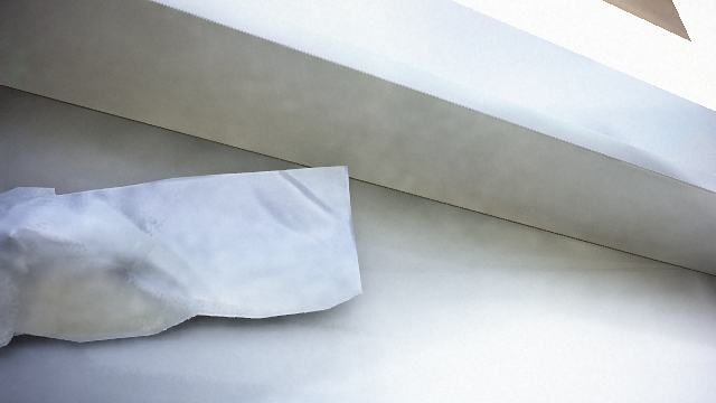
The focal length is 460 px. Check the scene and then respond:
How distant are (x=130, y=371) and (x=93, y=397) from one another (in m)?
0.02

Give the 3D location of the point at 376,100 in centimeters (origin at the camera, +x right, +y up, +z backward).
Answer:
(1.1, 6.2, -28.0)

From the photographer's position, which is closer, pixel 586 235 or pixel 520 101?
pixel 520 101

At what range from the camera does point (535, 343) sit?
34.6 centimetres

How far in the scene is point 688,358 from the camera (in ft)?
1.31

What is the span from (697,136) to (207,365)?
40.5 cm

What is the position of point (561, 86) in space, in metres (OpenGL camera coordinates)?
(0.146, 0.083, -0.332)

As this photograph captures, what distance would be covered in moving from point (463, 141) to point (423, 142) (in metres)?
0.03

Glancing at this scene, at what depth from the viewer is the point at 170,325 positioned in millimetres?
251

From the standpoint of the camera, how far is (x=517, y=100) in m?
0.30

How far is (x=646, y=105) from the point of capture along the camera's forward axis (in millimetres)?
365

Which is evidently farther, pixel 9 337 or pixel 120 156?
pixel 120 156

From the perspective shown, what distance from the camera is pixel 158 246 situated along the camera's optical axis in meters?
0.24

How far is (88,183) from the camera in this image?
0.28 meters

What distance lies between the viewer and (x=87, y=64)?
0.27 metres

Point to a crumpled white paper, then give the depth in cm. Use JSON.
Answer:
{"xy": [106, 288], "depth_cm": 24.1}

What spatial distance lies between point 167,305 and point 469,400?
0.20m

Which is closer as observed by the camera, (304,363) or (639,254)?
(304,363)
